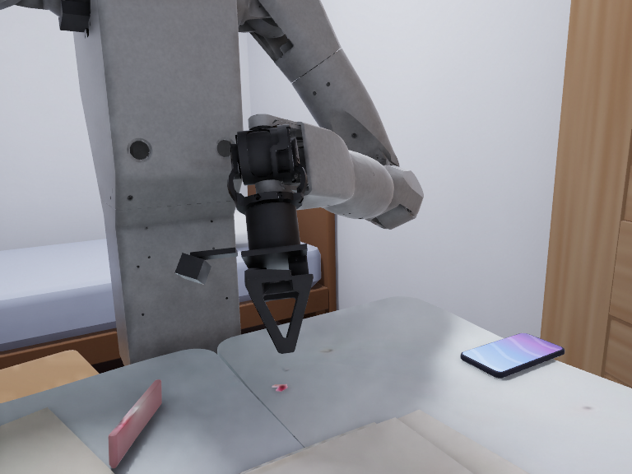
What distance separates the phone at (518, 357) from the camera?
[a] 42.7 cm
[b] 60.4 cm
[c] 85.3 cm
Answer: [b] 60.4 cm
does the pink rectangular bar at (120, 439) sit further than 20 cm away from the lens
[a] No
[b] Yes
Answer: [b] Yes
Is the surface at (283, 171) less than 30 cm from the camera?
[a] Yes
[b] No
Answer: [b] No
